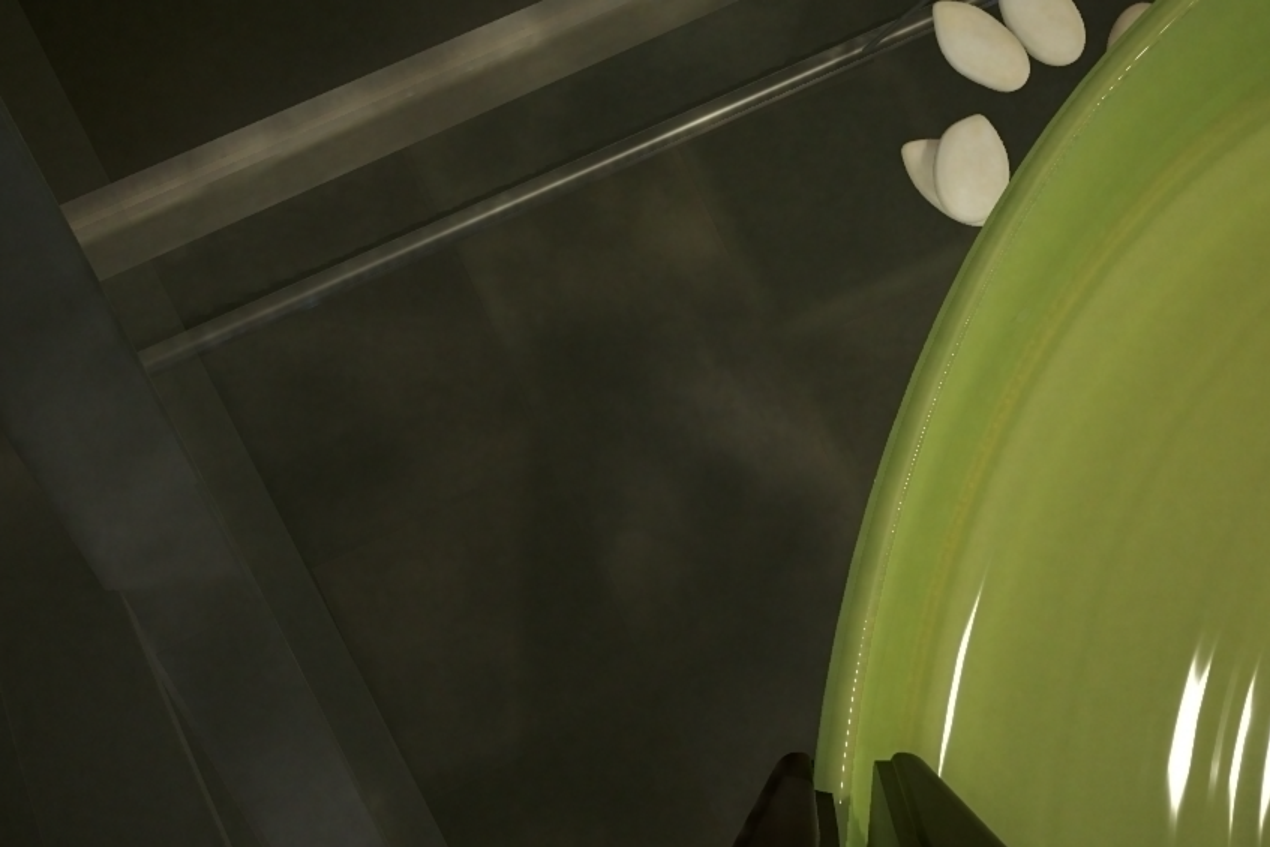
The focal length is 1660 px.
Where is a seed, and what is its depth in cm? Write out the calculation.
Pixel: (966, 183)
Endpoints: (932, 168), (1009, 168)
Span in the image = 1009 − 932 = 77 px
True span ≈ 1.3 cm
Depth = focal length × true span / span in the image = 1660 × 1.3 / 77 = 28.0 cm
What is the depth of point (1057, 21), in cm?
26.9
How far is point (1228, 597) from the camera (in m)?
0.129
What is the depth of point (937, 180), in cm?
25.6
